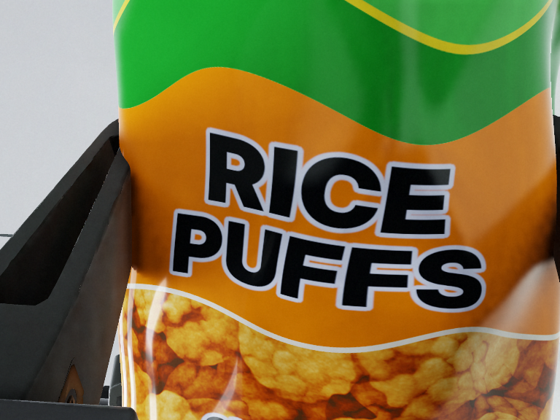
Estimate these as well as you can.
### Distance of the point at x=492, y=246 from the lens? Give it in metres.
0.096 meters

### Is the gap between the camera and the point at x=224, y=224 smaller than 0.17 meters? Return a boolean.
true

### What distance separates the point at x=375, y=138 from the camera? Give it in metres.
0.088 meters

